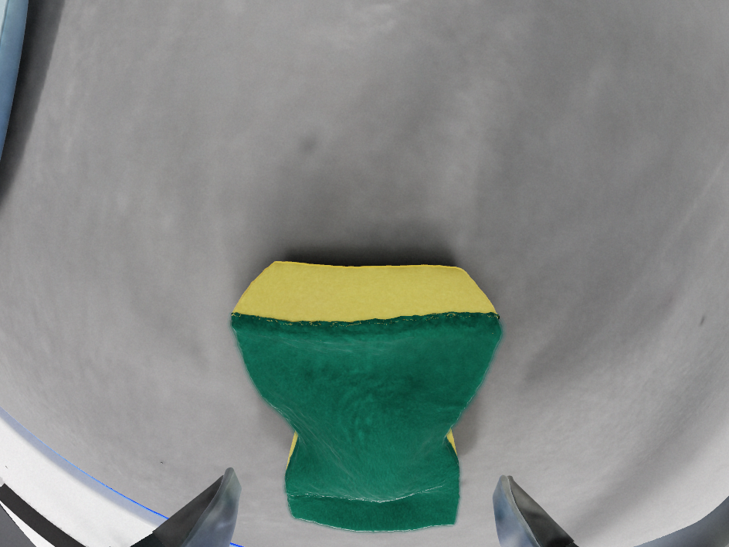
Q1. Measure how far pixel column 144, row 282 is from the gripper's fingertips.
A1. Distance is 109 millimeters.

Q2. How far to the left or right of where the gripper is pointing is pixel column 684, row 45?
A2. Approximately 126 millimeters to the right.

Q3. How far apart sideways are the gripper tips and pixel column 38, row 372, and in what direction?
A3. 204 millimeters to the left, approximately.

